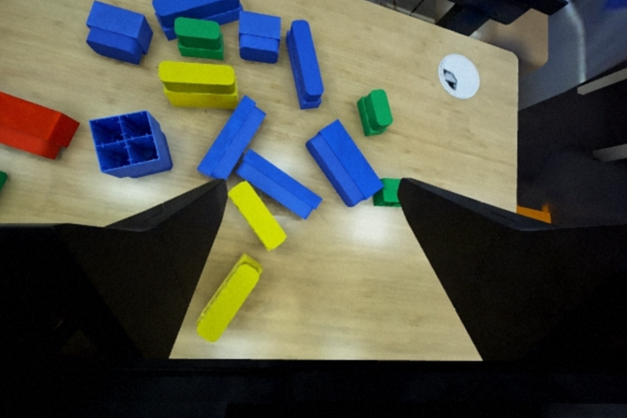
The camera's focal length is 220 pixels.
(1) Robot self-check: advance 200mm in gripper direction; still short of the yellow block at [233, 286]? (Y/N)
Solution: N
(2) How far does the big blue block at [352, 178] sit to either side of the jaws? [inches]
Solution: right: 3.2in
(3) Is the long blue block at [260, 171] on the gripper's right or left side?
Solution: left
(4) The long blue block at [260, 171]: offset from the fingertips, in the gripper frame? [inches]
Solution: left: 2.2in, down: 3.0in, forward: 7.3in
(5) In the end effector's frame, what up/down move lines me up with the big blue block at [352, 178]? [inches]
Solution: down: 3.7in
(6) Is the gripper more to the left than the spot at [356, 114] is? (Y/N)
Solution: Y
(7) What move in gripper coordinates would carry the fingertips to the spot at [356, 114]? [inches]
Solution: right: 4.0in, down: 0.8in, forward: 12.0in
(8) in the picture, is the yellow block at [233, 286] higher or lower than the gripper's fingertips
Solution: lower
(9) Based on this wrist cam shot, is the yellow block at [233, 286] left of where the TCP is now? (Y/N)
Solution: Y
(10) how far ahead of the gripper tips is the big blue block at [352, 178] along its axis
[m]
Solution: 0.203m
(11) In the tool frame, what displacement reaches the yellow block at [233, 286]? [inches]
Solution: left: 3.1in, down: 6.8in, forward: 2.8in
